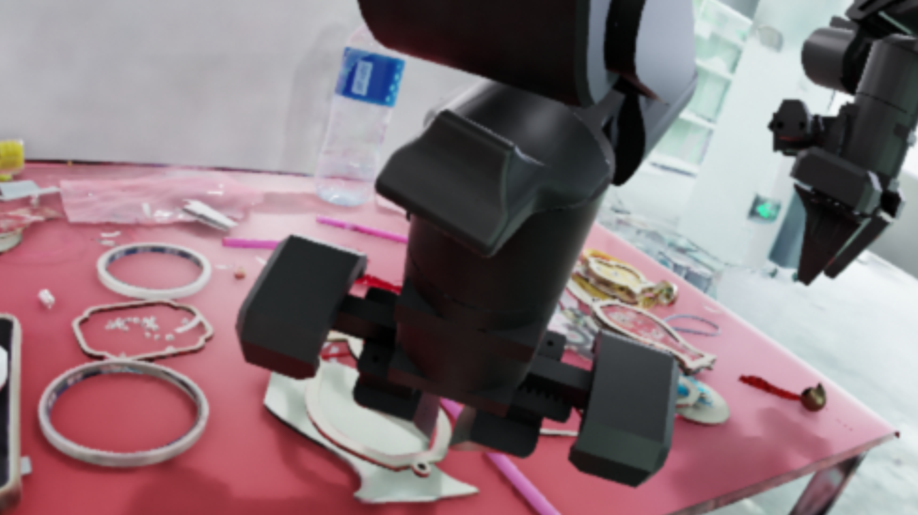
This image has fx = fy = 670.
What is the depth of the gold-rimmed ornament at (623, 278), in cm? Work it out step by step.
Actual size ≈ 8.2 cm
Edges: (585, 261), (652, 292)
Size in pixels = sqrt((652 - 585)^2 + (292 - 261)^2) = 74 px
Distance = focal length * actual size / size in pixels = 670 * 8.2 / 74 = 74.2 cm
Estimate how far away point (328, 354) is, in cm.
41.8
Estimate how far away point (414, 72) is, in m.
0.766
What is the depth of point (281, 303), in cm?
26.1
